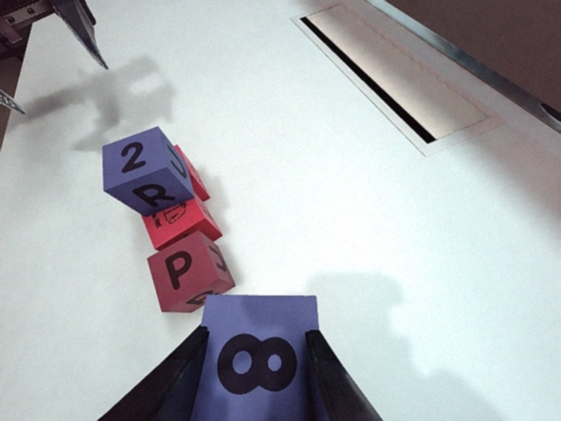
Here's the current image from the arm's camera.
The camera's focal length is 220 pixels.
Q: Based on this photo, what's the distance between the red block seen at <181, 267> and the flat rectangular panel seen at <438, 110> (meters)?
A: ~0.366 metres
Q: Based on this photo, what's the distance between the point at <550, 397> and the purple block seen at <137, 166> (meters)?
A: ~0.358 metres
Q: Based on this photo, what's the distance between the point at <500, 96> and the point at <227, 228> (meters)?
A: ~0.405 metres
Q: Based on this photo, what's the distance between the point at <550, 136> and the point at <543, 341> (meters)?
A: ~0.240 metres
Q: Based on this photo, what's the distance between the point at <237, 32> and the point at <507, 204> (meters)?
A: ~0.524 metres
Q: How far does the flat rectangular panel seen at <438, 110> lie from the point of view of this shot (meters)?
A: ~0.292 metres
Q: Give me the range from the camera to the purple block seen at <137, 166>. [meters]
A: ~0.168 metres
